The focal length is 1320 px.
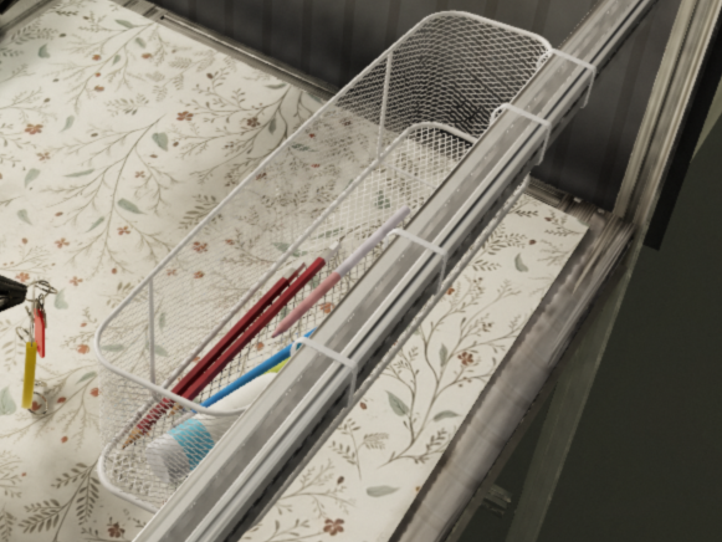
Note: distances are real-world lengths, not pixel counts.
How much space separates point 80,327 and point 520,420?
429mm

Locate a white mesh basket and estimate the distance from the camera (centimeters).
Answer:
(152,356), 75.5 centimeters

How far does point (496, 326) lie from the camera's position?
1.331 metres

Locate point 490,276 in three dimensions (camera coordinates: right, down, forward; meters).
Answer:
(0.136, 0.006, 1.379)

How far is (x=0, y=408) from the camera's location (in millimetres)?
1197

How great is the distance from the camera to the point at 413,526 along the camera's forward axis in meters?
1.162

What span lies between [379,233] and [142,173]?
1.979 feet

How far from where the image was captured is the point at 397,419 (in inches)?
48.59

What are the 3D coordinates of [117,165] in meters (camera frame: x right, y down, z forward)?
(-0.261, -0.113, 1.436)

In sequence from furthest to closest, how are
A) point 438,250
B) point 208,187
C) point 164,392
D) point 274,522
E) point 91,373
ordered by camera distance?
1. point 208,187
2. point 91,373
3. point 274,522
4. point 438,250
5. point 164,392

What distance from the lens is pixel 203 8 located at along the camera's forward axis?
1685mm

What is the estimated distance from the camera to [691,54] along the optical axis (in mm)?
1308

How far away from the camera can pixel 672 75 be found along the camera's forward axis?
1347mm

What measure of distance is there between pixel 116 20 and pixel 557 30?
546 millimetres

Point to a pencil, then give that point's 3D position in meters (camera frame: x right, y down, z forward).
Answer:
(295, 271), at (-0.042, 0.000, 0.857)

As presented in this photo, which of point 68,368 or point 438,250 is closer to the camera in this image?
point 438,250

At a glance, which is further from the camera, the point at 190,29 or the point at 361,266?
the point at 190,29

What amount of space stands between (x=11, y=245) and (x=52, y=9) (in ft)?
1.320

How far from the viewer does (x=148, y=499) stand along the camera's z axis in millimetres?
1146
